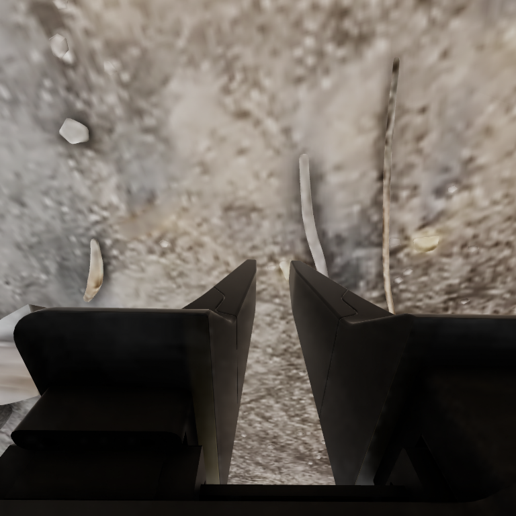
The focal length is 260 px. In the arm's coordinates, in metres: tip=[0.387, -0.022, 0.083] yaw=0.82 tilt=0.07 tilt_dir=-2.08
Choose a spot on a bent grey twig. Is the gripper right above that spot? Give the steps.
Bent grey twig: at (309, 224)
Going straight down, the gripper lands at: (273, 235)
Error right in the image ~ 0.019 m
Error up in the image ~ 0.010 m
Image right, in the arm's axes = (cos(yaw), sin(yaw)) = (cos(0.82), sin(0.82)) = (0.682, 0.731)
Image up, in the arm's axes = (-sin(yaw), cos(yaw)) = (-0.731, 0.682)
Move = error right * image right + error up * image up = 0.019 * (0.682, 0.731) + 0.010 * (-0.731, 0.682) = (0.006, 0.021) m
New position = tip + move = (0.387, -0.022) + (0.006, 0.021) = (0.393, -0.001) m
Distance to move = sqrt(0.006**2 + 0.021**2) = 0.022 m
Lined up (within 0.02 m)? 0.022 >= 0.02, so no
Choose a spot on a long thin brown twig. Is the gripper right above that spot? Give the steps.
Long thin brown twig: at (388, 169)
Going straight down, the gripper lands at: (273, 235)
Error right in the image ~ 0.055 m
Error up in the image ~ 0.039 m
Image right, in the arm's axes = (cos(yaw), sin(yaw)) = (cos(0.82), sin(0.82)) = (0.682, 0.731)
Image up, in the arm's axes = (-sin(yaw), cos(yaw)) = (-0.731, 0.682)
Move = error right * image right + error up * image up = 0.055 * (0.682, 0.731) + 0.039 * (-0.731, 0.682) = (0.009, 0.067) m
New position = tip + move = (0.387, -0.022) + (0.009, 0.067) = (0.396, 0.045) m
Distance to move = sqrt(0.009**2 + 0.067**2) = 0.068 m
Lined up (within 0.02 m)? 0.068 >= 0.02, so no
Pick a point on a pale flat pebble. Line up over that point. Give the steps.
Pale flat pebble: at (81, 134)
Going straight down, the gripper lands at: (273, 235)
Error right in the image ~ -0.097 m
Error up in the image ~ 0.051 m
Image right, in the arm's axes = (cos(yaw), sin(yaw)) = (cos(0.82), sin(0.82)) = (0.682, 0.731)
Image up, in the arm's axes = (-sin(yaw), cos(yaw)) = (-0.731, 0.682)
Move = error right * image right + error up * image up = -0.097 * (0.682, 0.731) + 0.051 * (-0.731, 0.682) = (-0.103, -0.036) m
New position = tip + move = (0.387, -0.022) + (-0.103, -0.036) = (0.284, -0.058) m
Distance to move = sqrt((-0.103)**2 + (-0.036)**2) = 0.109 m
Lined up to begin with (within 0.02 m)? 0.109 >= 0.02, so no
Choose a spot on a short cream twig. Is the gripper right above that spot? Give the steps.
Short cream twig: at (95, 276)
Going straight down, the gripper lands at: (273, 235)
Error right in the image ~ -0.111 m
Error up in the image ~ -0.031 m
Image right, in the arm's axes = (cos(yaw), sin(yaw)) = (cos(0.82), sin(0.82)) = (0.682, 0.731)
Image up, in the arm's axes = (-sin(yaw), cos(yaw)) = (-0.731, 0.682)
Move = error right * image right + error up * image up = -0.111 * (0.682, 0.731) + (-0.031) * (-0.731, 0.682) = (-0.053, -0.102) m
New position = tip + move = (0.387, -0.022) + (-0.053, -0.102) = (0.334, -0.124) m
Distance to move = sqrt((-0.053)**2 + (-0.102)**2) = 0.115 m
Lined up (within 0.02 m)? 0.115 >= 0.02, so no
